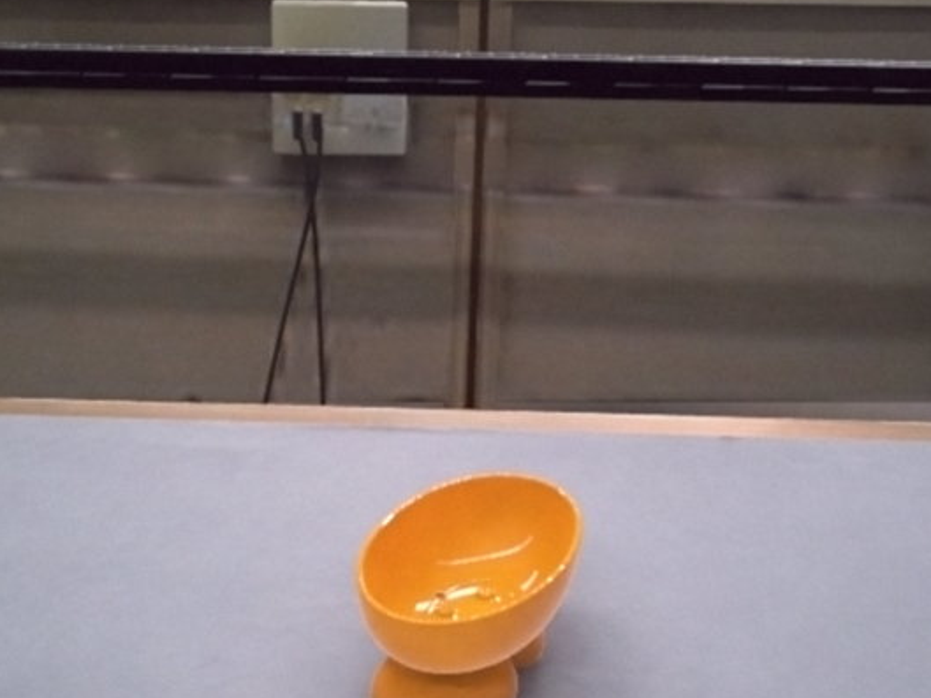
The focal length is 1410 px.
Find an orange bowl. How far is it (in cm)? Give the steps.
Location: (451, 567)
Edge pixels: (359, 602), (561, 602)
Size in the image = 561 − 359 = 202 px
True size ≈ 7.5 cm
Distance = focal length × true size / size in the image = 1410 × 7.5 / 202 = 52.4 cm
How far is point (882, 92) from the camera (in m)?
1.292
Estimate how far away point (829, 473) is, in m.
0.732
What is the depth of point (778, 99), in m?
1.293
